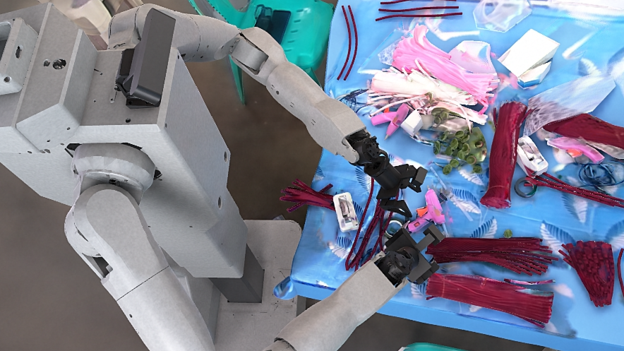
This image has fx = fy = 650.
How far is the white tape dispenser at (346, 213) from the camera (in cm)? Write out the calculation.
Actual span ~ 10.7 cm
Edges: (341, 193), (350, 230)
Span in pixels = sqrt((350 - 341)**2 + (230 - 193)**2) = 38 px
Depth = focal length * actual span / span in pixels = 650 * 10.7 / 38 = 183.0 cm
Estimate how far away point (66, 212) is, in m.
2.819
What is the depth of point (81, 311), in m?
2.601
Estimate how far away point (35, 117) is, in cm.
109.8
